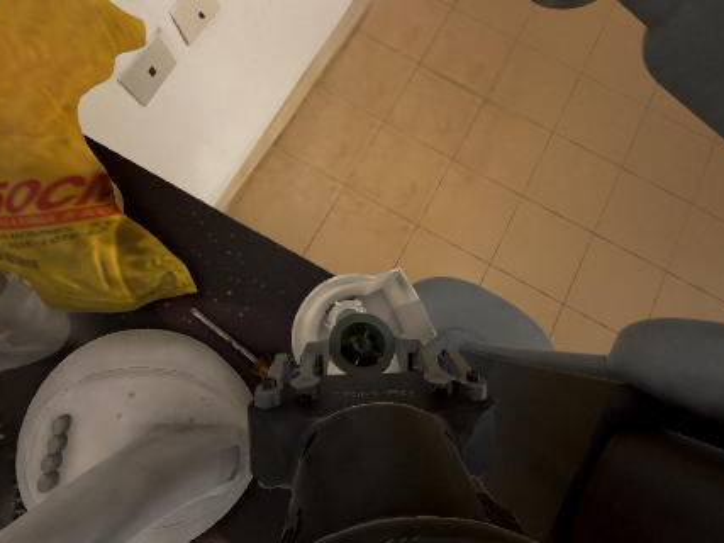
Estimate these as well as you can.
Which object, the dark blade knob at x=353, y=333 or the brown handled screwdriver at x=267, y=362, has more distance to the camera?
The brown handled screwdriver.
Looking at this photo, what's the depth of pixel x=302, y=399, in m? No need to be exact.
Around 0.11 m.
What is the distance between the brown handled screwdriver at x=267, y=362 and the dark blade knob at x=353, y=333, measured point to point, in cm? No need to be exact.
Around 15 cm.
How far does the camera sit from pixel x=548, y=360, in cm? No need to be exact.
Around 36 cm.
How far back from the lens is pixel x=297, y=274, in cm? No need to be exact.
Around 37 cm.
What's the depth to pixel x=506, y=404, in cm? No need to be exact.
Around 38 cm.
